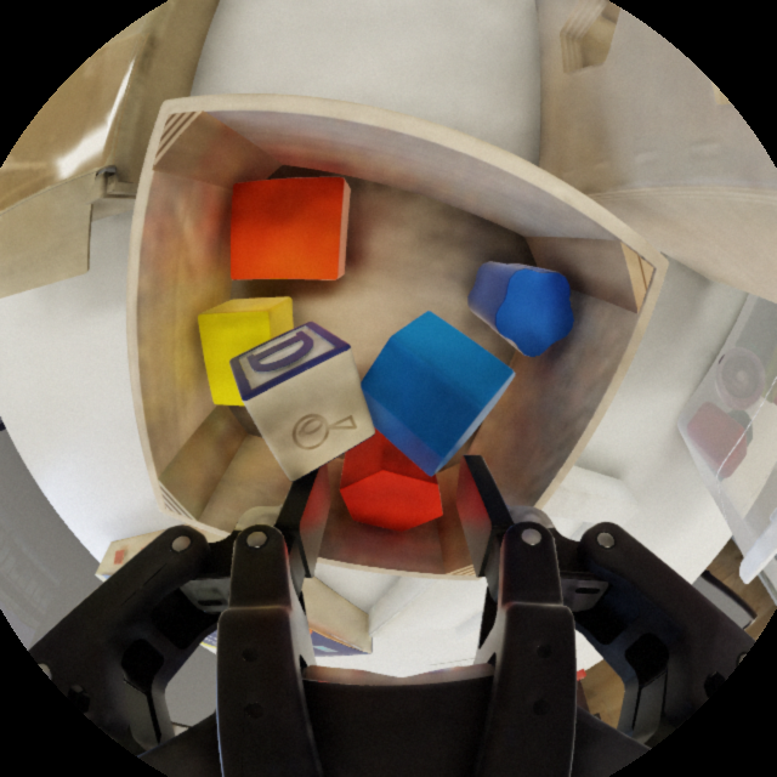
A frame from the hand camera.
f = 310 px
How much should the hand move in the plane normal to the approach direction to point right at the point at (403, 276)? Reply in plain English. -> Aiming the tool tip at the point at (403, 276) without moving forward requires 4 millimetres right and 67 millimetres up.
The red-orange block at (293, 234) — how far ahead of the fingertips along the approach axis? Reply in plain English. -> Counting only the direction the gripper points, the red-orange block at (293, 234) is ahead of the jaw tips by 7 millimetres.
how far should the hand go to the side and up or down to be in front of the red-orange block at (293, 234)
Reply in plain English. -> Depth aside, aligning with the red-orange block at (293, 234) needs a move of 32 millimetres left and 81 millimetres up.
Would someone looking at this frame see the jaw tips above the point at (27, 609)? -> Yes.
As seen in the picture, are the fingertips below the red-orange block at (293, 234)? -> Yes.
